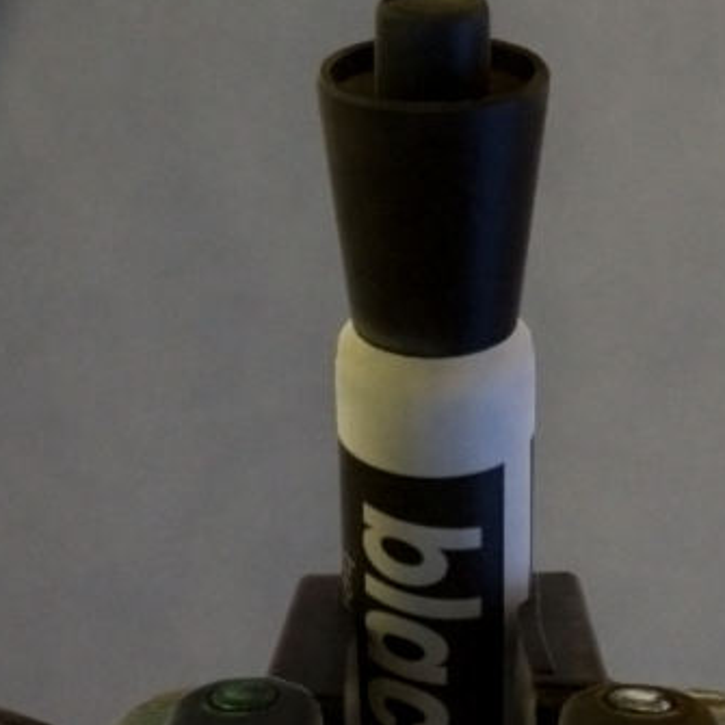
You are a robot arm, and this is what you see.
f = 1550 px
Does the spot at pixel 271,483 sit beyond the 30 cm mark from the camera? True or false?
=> false
